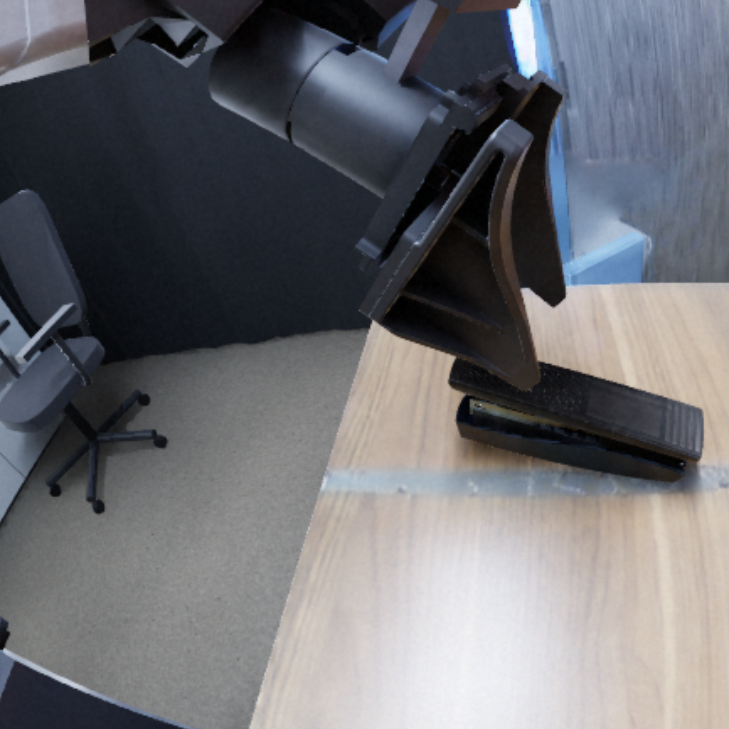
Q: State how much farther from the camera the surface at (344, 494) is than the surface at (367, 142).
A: In this image, the surface at (344, 494) is behind the surface at (367, 142) by roughly 5.1 inches.
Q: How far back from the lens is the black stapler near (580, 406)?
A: The black stapler near (580, 406) is at a depth of 9.7 inches.
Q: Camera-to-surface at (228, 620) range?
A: From the look of it, the surface at (228, 620) is 45.2 inches from the camera.
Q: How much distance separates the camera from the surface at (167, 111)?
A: The distance from the camera to the surface at (167, 111) is 57.3 inches.
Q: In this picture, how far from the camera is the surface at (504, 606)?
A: Along the camera's viewing axis, the surface at (504, 606) is 8.8 inches out.
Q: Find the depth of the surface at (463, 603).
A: Relative to the camera, the surface at (463, 603) sits at a depth of 9.1 inches.
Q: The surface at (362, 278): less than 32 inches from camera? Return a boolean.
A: False
